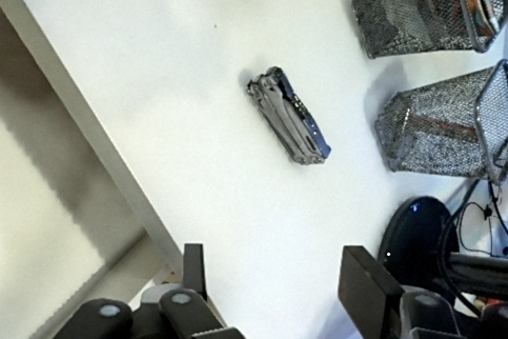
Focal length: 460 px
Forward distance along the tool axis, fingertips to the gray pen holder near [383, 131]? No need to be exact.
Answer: 35 centimeters along the approach axis.
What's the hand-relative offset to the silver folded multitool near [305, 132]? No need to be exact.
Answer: Go 7 centimeters to the right, 2 centimeters up and 22 centimeters forward.
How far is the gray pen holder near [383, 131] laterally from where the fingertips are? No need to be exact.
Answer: 19 centimeters to the right, more or less.
